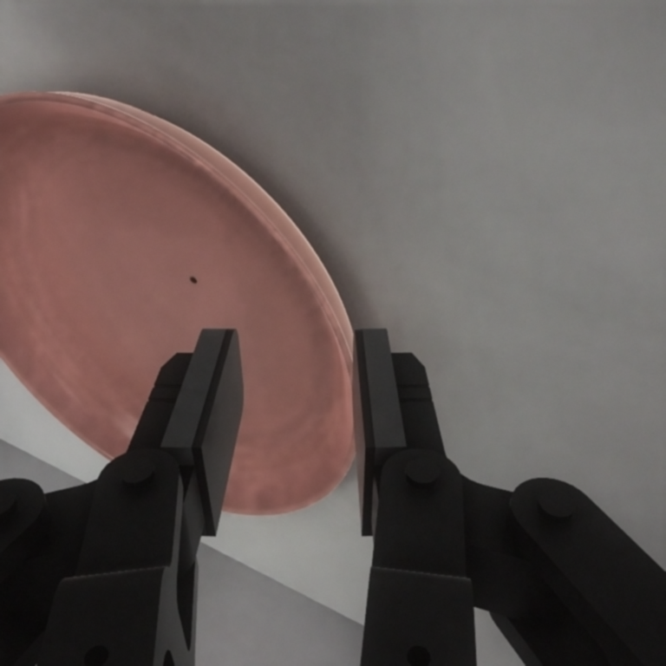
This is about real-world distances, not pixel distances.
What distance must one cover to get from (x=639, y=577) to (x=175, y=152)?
0.605 feet

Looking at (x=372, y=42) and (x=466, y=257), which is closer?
(x=372, y=42)

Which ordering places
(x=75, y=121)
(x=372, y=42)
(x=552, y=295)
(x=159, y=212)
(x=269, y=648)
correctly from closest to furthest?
(x=372, y=42) < (x=552, y=295) < (x=75, y=121) < (x=159, y=212) < (x=269, y=648)

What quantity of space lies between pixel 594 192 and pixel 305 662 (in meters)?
0.32

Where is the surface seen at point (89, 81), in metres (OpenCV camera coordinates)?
(-0.086, -0.089, 0.220)

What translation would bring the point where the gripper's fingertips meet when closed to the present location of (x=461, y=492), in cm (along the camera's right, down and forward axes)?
(2.7, 1.3, -4.0)

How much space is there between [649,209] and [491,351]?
0.07m

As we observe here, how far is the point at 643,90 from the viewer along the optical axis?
14.9cm

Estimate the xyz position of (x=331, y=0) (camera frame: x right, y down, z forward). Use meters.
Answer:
(0.000, -0.089, 0.168)

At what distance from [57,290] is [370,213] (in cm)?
17.5

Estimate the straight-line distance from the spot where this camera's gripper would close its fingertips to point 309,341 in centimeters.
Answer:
11.4

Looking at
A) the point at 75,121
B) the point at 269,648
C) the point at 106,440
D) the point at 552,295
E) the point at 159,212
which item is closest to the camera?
the point at 552,295

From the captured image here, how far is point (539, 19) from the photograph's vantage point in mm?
150

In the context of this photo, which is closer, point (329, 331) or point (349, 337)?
point (349, 337)

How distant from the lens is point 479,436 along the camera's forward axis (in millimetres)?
241

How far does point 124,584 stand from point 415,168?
14.6cm

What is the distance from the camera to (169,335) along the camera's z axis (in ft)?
0.93

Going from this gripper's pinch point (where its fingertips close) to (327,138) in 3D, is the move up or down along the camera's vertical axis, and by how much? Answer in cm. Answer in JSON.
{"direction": "up", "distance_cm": 7.0}

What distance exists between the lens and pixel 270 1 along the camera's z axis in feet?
0.57

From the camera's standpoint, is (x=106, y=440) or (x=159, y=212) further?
(x=106, y=440)

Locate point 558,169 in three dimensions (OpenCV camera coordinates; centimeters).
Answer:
(6.1, -4.4, 16.9)

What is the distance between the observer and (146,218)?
24.3 cm

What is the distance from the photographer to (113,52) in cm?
20.8

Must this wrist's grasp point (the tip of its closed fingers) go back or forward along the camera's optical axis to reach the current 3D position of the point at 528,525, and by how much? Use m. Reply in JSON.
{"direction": "back", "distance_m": 0.045}

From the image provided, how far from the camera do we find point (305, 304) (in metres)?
0.23

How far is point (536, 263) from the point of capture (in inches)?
7.38

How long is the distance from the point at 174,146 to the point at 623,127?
12.2cm
